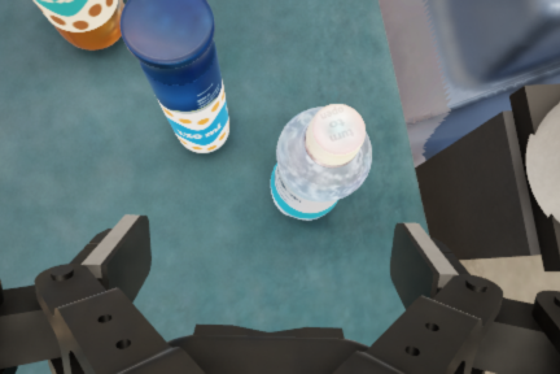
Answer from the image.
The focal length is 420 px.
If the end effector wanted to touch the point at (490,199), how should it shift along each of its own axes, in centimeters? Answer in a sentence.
The hand-frame displacement from the fingertips to the point at (490,199) is 22.6 centimeters to the right, 8.8 centimeters down and 27.7 centimeters forward.
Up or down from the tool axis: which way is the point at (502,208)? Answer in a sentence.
In the gripper's frame, pointing straight at the point at (502,208) requires the gripper to move down.
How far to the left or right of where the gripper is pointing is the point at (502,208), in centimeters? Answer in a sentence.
The off-center distance of the point at (502,208) from the gripper centerline is 22.8 centimeters to the right.
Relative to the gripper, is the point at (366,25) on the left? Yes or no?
no
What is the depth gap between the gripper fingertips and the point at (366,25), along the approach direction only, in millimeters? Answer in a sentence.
The along-axis distance from the fingertips to the point at (366,25) works out to 311 millimeters.
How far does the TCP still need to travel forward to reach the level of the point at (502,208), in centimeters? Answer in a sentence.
The forward offset of the point at (502,208) from the gripper's fingertips along the tool axis is 25.6 centimeters.
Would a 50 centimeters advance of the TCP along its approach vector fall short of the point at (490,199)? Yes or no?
no
